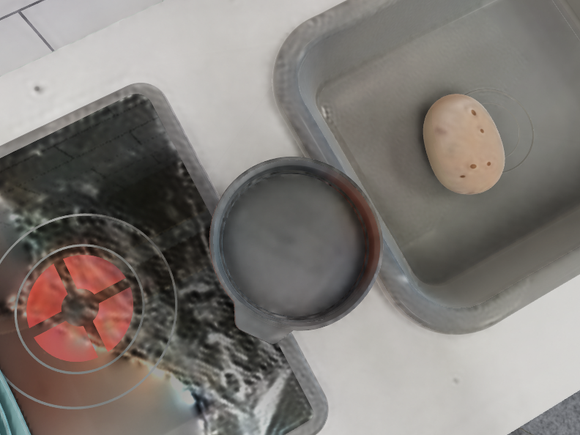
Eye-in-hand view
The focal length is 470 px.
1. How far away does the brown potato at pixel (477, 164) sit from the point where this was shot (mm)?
267 mm
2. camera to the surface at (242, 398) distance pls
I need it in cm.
21.6 cm
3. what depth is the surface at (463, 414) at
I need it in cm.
22.5 cm
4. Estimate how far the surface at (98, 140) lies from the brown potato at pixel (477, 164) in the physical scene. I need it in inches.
8.1 in
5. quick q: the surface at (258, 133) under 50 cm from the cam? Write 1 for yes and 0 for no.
1
